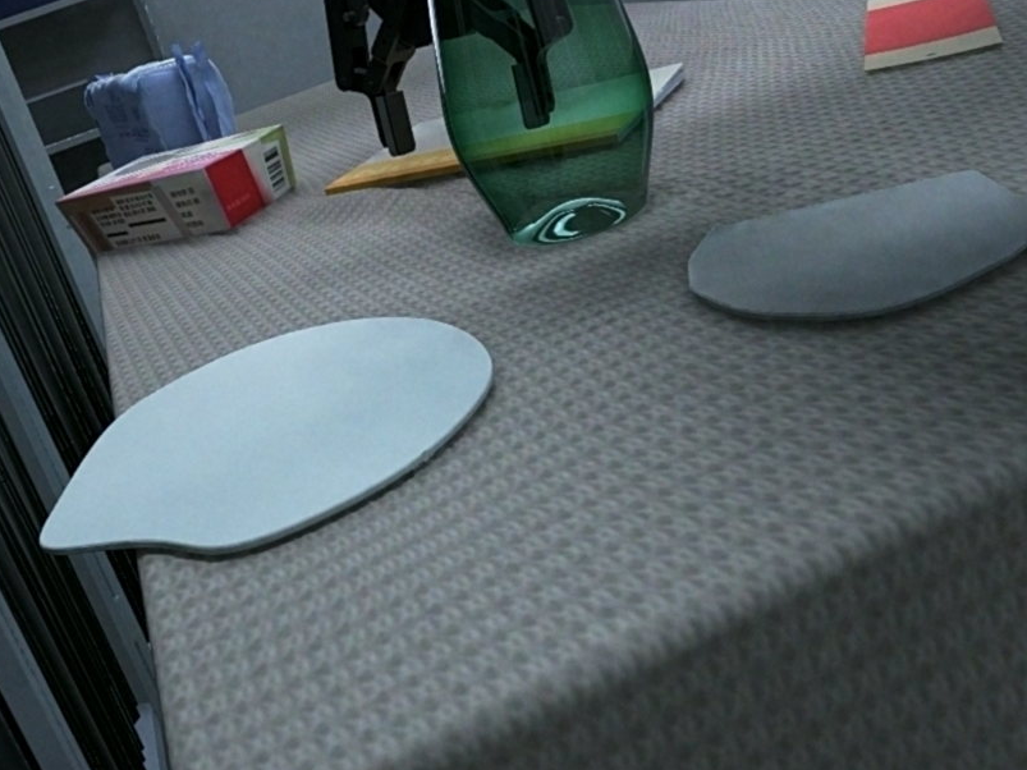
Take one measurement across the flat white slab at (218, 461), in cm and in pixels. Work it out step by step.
True span ≈ 17.6 cm
Endpoints: (39, 538), (484, 348)
Span in the image = √((484 − 39)² + (538 − 348)²) = 484 px
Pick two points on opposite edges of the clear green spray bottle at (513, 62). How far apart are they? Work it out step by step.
True span ≈ 9.0 cm
Endpoints: (438, 88), (631, 23)
Span in the image = √((631 − 438)² + (88 − 23)²) = 204 px
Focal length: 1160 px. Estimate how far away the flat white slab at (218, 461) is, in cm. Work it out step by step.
Distance = focal length × true span ÷ span in the image = 1160 × 17.6 ÷ 484 = 42.2 cm
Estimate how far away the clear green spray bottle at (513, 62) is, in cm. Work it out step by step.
Distance = focal length × true span ÷ span in the image = 1160 × 9.0 ÷ 204 = 51.2 cm
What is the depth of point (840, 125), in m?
0.577
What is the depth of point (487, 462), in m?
0.366
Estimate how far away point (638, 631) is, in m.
0.266
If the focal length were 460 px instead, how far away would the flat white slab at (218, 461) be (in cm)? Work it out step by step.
Distance = focal length × true span ÷ span in the image = 460 × 17.6 ÷ 484 = 16.7 cm
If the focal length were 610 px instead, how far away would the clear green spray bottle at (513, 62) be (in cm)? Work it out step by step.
Distance = focal length × true span ÷ span in the image = 610 × 9.0 ÷ 204 = 26.9 cm
